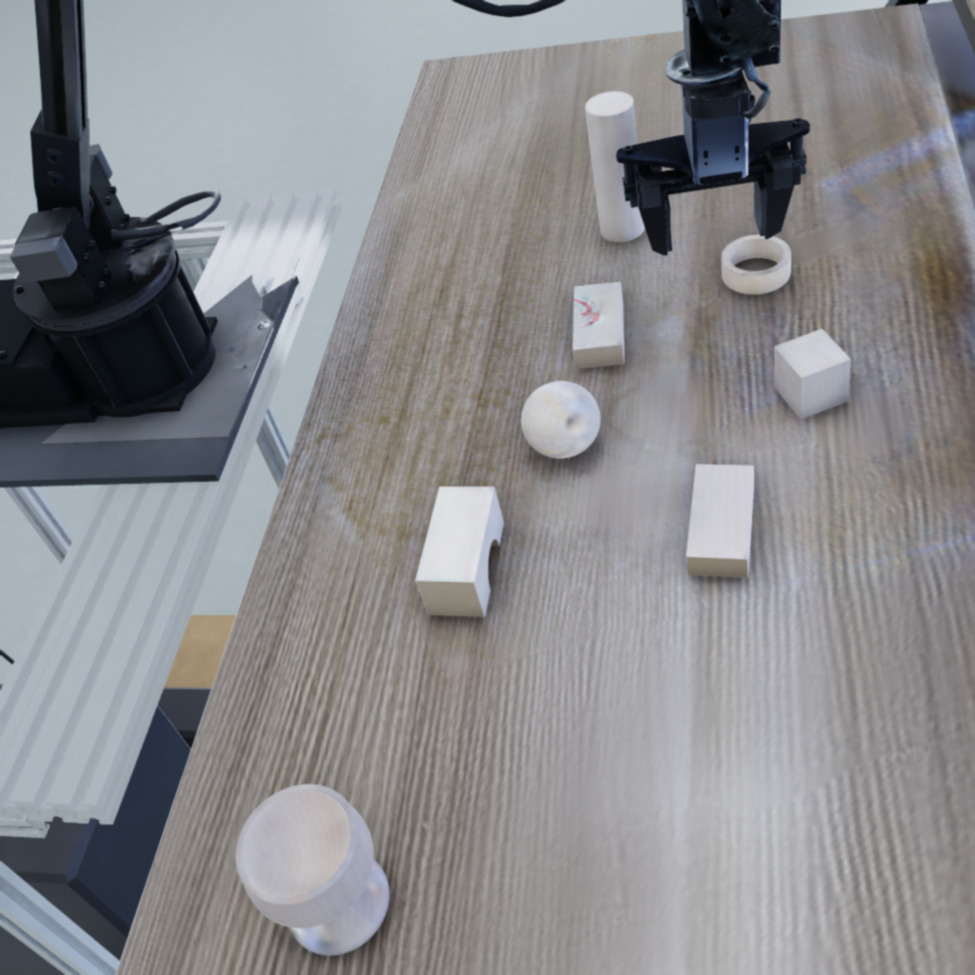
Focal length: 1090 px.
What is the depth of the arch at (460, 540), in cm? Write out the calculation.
Physical size ≈ 6.7 cm
Opposite edges: (446, 615), (472, 486)
Apparent size = √((472 - 446)² + (615 - 486)²) = 132 px
Depth = focal length × physical size / apparent size = 1090 × 6.7 / 132 = 55.3 cm
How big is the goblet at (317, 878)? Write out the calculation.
Physical size ≈ 7.2 cm
Opposite edges: (273, 794), (354, 949)
Apparent size = √((354 - 273)² + (949 - 794)²) = 175 px
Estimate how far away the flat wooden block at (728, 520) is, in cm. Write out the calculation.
Physical size ≈ 3.0 cm
Opposite edges: (690, 518), (752, 522)
Apparent size = √((752 - 690)² + (522 - 518)²) = 62 px
Depth = focal length × physical size / apparent size = 1090 × 3.0 / 62 = 52.7 cm
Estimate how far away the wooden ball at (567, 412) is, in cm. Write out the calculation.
Physical size ≈ 4.2 cm
Opposite edges: (533, 447), (588, 392)
Apparent size = √((588 - 533)² + (447 - 392)²) = 78 px
Depth = focal length × physical size / apparent size = 1090 × 4.2 / 78 = 58.7 cm
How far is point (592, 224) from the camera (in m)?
0.745
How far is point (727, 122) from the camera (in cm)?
55.2
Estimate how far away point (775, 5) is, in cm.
52.8
